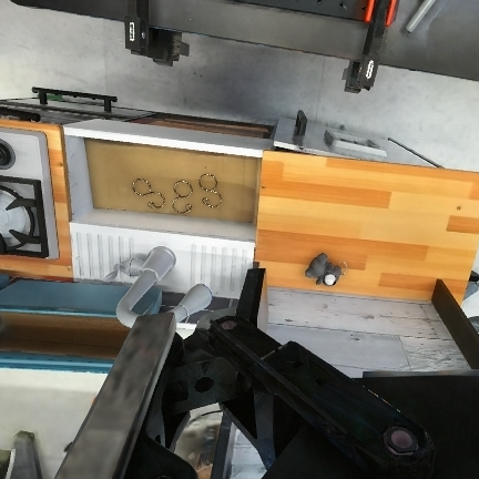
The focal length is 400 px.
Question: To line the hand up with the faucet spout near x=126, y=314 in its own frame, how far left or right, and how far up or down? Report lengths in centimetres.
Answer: The gripper should go 25.5 centimetres left and 20.7 centimetres down.

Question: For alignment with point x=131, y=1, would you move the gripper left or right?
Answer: Left, as far as I can tell.

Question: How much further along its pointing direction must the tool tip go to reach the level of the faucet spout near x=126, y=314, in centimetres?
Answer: I'd say 30.5 centimetres.

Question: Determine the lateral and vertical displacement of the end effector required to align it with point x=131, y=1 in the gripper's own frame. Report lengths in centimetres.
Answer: In the gripper frame, pointing the fingers straight at point x=131, y=1 calls for a shift of 20.6 centimetres left and 15.8 centimetres up.

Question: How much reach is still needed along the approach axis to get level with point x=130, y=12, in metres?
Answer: 0.328 metres or so.

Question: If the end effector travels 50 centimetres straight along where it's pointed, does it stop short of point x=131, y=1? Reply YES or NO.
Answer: NO

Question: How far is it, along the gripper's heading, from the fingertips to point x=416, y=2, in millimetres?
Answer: I'd say 375 millimetres.

